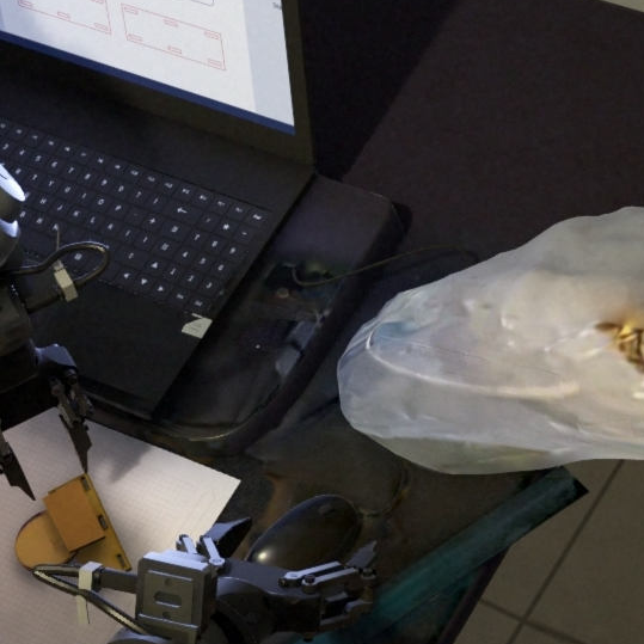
Checking: how far is the laptop stand seen at (231, 380) from the translucent white plastic bag seen at (435, 357)? In centimetres, please. Digits only.
=> 18
Let me know whether the teal flat strip seen at (544, 508) is farther from the camera than 100 centimeters.
=> yes
Estimate the camera's range to the round wooden disc seen at (28, 547). In centimetres, please. Digits only.
=> 175
Can you tell how far the surface at (247, 418) is from the camera? In centimetres, please. Digits only.
=> 176
what's the real distance the round wooden disc seen at (28, 547) to the surface at (192, 12)
In centimetres, please. Digits only.
=> 45
How far apart are the surface at (164, 581) and the teal flat strip seen at (544, 508) in real space, point to point? In centimetres, please. Digits only.
=> 48
